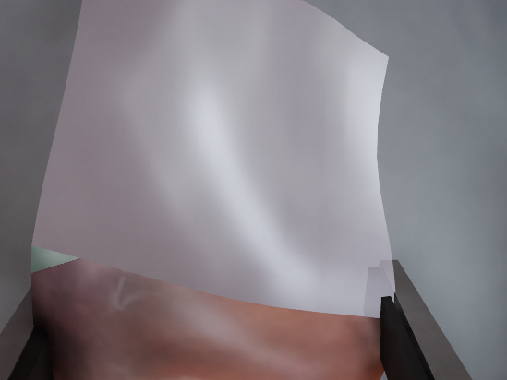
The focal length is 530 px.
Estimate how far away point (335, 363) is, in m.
0.10
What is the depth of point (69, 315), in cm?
9.4
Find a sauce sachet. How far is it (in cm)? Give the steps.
Position in the image: (203, 141)
Endpoints: (47, 166), (377, 166)
Apparent size = 377 − 47 = 330 px
Physical size ≈ 6.1 cm
Depth = focal length × physical size / apparent size = 530 × 6.1 / 330 = 9.8 cm
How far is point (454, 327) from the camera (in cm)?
14.9
